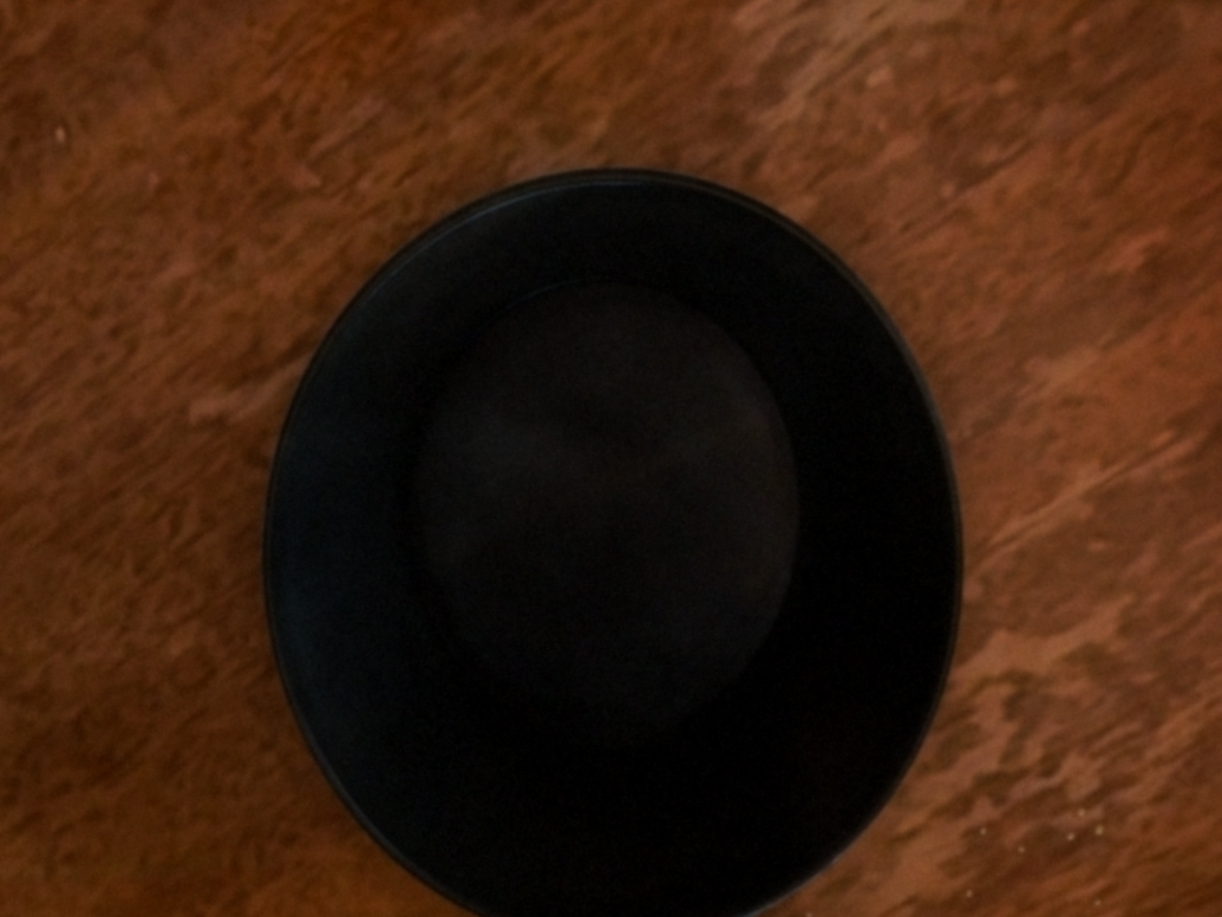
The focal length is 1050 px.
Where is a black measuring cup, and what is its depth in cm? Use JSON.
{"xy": [570, 546], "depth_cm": 15.8}
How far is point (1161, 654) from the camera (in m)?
0.167
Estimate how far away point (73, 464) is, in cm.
16.0
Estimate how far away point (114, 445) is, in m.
0.159
